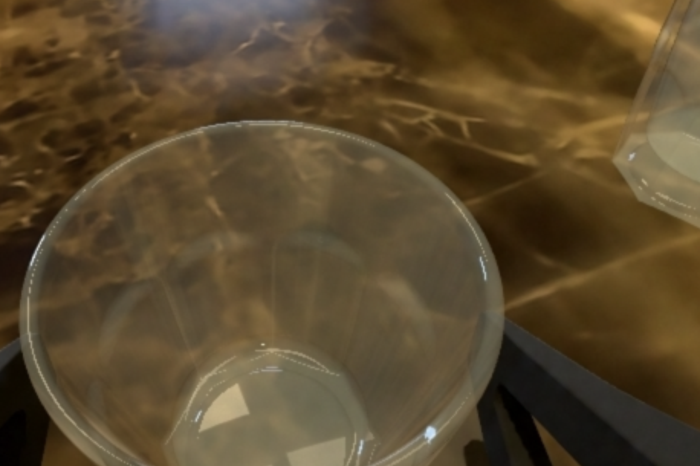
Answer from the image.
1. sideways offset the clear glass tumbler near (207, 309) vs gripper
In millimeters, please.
left by 15mm
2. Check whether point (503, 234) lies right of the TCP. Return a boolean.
true
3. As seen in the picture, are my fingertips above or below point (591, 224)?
below
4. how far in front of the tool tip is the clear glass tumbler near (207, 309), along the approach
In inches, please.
1in
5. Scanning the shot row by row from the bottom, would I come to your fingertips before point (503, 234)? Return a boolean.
true
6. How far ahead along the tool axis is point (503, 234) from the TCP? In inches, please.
4in
